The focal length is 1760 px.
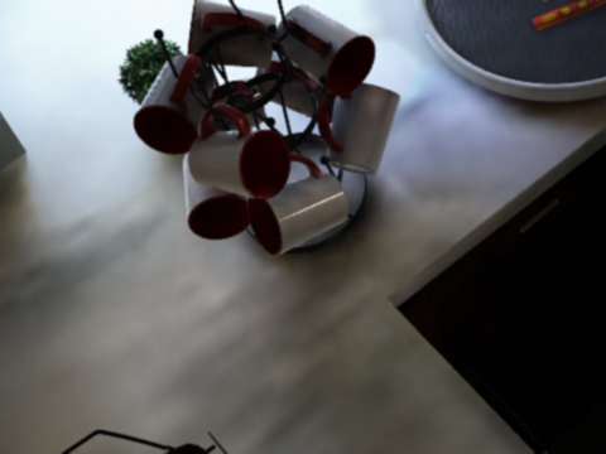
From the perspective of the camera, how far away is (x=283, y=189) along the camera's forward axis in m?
2.28

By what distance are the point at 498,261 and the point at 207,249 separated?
16.22 inches

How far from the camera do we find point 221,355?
2390 millimetres

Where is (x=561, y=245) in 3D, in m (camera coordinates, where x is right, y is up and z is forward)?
(0.380, -0.027, 2.587)

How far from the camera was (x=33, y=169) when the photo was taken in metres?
2.63

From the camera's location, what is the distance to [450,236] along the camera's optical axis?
7.882 ft

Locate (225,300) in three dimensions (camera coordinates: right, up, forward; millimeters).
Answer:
(-107, -102, 2434)

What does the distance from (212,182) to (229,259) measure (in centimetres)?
26.1

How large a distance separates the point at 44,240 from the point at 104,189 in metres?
0.11

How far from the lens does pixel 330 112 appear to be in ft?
7.56

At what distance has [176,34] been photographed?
8.887 ft

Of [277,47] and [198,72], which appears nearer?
[277,47]

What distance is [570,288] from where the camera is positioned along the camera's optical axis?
105.94 inches

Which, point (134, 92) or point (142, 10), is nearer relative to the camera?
point (134, 92)

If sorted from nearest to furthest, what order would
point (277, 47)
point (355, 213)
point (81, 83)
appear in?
point (277, 47)
point (355, 213)
point (81, 83)

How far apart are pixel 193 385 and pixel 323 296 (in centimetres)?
21.3

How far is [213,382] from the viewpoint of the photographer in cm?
237.0
